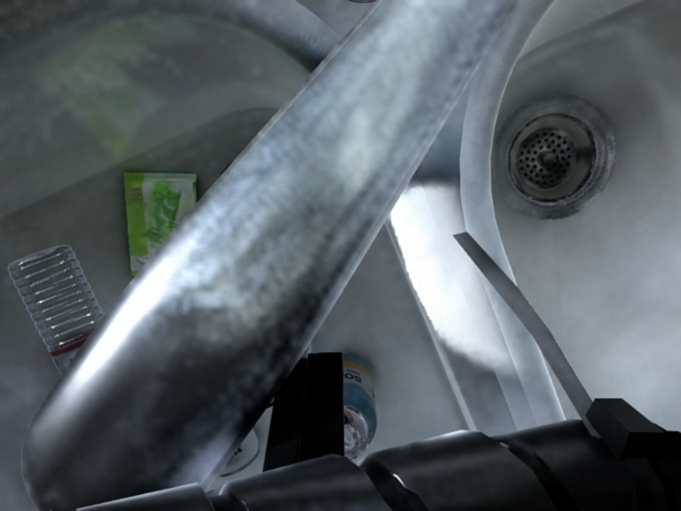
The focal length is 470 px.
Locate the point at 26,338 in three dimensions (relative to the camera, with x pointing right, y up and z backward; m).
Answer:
(-0.334, -0.088, -0.495)

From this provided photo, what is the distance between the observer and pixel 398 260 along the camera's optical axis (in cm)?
49.2

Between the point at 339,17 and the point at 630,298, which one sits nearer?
the point at 339,17

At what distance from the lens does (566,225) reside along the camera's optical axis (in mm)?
452

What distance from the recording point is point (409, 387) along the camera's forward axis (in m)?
0.537

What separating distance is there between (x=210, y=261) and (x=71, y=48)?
0.255m

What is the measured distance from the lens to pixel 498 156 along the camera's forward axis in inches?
17.25

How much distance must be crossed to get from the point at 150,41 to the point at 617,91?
39.5 centimetres

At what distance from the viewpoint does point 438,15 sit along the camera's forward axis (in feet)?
0.307

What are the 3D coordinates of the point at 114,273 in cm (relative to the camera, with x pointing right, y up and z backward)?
(-25.1, -2.0, -51.9)

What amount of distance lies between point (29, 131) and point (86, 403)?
0.340 meters

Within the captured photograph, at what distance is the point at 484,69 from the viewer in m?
0.232

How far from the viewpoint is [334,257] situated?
0.073m

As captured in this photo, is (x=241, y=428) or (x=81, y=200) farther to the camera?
(x=81, y=200)

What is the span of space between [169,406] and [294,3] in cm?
21.6

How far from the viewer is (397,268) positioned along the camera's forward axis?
500mm

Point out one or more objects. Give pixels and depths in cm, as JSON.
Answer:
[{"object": "sink strainer", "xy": [567, 155], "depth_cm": 45.6}]
